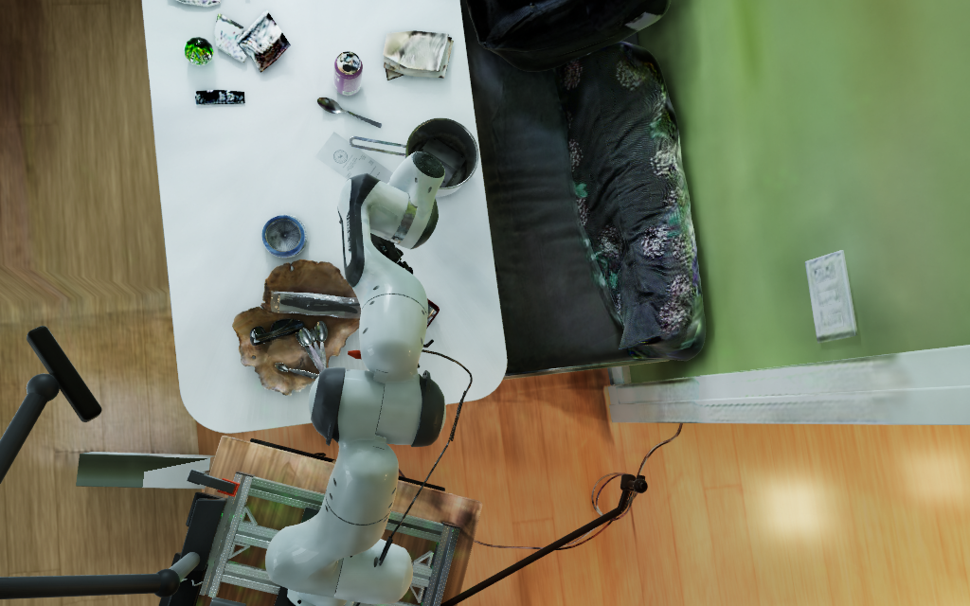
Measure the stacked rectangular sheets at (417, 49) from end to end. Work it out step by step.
True size ~ 14.5 cm
Endpoints: (384, 46), (443, 52)
Size in the image = sqrt((443 - 384)**2 + (52 - 46)**2) = 59 px
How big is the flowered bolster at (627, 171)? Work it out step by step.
True size ~ 84.8 cm
Endpoints: (605, 46), (662, 358)
Size in the image = sqrt((662 - 605)**2 + (358 - 46)**2) = 317 px
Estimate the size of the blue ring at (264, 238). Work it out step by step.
True size ~ 9.9 cm
Endpoints: (273, 216), (293, 255)
Size in the image = sqrt((293 - 273)**2 + (255 - 216)**2) = 44 px
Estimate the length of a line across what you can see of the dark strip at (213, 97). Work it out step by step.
True size ~ 11.1 cm
Endpoints: (195, 97), (244, 97)
Size in the image = 244 - 195 = 49 px
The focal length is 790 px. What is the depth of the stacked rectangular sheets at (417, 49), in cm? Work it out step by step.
Depth = focal length * true size / size in the image = 790 * 14.5 / 59 = 194.2 cm
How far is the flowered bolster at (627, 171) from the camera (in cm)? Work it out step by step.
Depth = focal length * true size / size in the image = 790 * 84.8 / 317 = 211.3 cm
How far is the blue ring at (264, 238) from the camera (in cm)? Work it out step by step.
Depth = focal length * true size / size in the image = 790 * 9.9 / 44 = 177.8 cm
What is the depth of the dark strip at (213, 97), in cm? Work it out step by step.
Depth = focal length * true size / size in the image = 790 * 11.1 / 49 = 179.0 cm
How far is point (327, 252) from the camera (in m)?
1.854
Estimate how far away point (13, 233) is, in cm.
240.7
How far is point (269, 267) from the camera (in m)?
1.823
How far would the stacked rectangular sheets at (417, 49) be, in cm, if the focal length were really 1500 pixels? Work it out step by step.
Depth = focal length * true size / size in the image = 1500 * 14.5 / 59 = 368.6 cm
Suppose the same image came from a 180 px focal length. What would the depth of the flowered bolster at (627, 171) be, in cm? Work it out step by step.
Depth = focal length * true size / size in the image = 180 * 84.8 / 317 = 48.2 cm
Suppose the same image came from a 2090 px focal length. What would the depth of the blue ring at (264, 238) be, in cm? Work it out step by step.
Depth = focal length * true size / size in the image = 2090 * 9.9 / 44 = 470.2 cm
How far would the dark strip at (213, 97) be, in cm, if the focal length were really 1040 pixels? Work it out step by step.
Depth = focal length * true size / size in the image = 1040 * 11.1 / 49 = 235.6 cm
